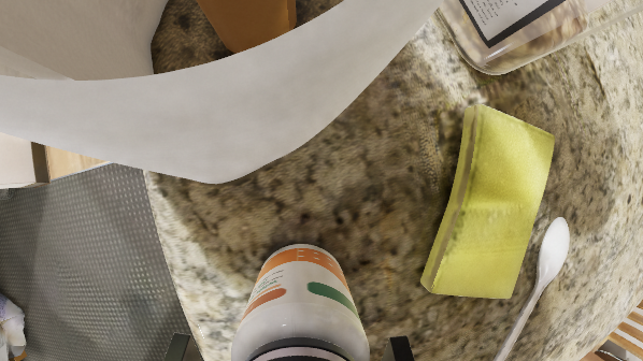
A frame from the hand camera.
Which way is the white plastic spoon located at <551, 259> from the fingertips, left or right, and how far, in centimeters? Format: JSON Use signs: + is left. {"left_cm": -18.8}
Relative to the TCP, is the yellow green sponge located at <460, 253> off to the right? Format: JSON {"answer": true}
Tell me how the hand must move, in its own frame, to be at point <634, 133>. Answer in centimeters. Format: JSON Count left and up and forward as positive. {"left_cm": -34.7, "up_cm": 6.8, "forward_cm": 8.6}
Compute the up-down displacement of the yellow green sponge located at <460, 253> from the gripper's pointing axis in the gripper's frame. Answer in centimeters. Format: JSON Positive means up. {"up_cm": 0.5}
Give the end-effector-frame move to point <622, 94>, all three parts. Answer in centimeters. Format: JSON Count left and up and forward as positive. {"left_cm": -32.3, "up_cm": 10.5, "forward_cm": 10.0}
